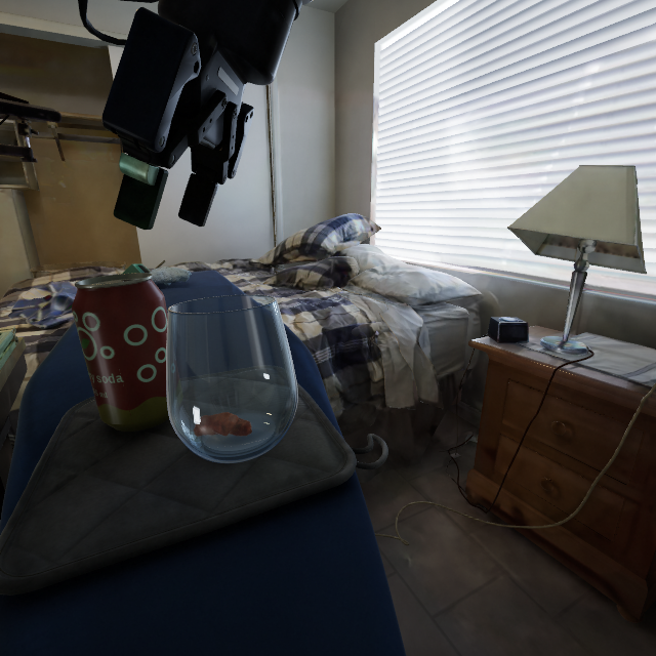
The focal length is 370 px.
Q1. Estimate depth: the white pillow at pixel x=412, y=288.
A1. 154.1cm

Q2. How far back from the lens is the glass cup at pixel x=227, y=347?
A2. 22.2cm

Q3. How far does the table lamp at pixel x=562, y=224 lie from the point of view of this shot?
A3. 99.3cm

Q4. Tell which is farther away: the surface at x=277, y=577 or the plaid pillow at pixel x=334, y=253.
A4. the plaid pillow at pixel x=334, y=253

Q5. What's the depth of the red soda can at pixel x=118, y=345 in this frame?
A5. 27.2cm

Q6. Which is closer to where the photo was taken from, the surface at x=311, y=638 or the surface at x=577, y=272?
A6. the surface at x=311, y=638

